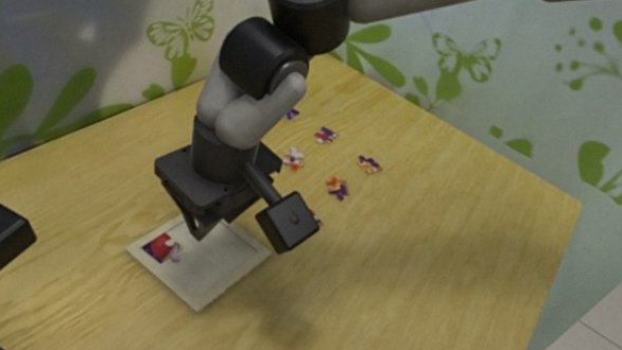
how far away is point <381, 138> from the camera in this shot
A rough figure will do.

76 centimetres

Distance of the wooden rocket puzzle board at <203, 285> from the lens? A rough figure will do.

49 centimetres

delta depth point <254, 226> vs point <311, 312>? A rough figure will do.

7 centimetres

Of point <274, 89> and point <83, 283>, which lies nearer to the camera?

Point <274, 89>

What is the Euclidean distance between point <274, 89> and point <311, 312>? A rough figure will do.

25 centimetres

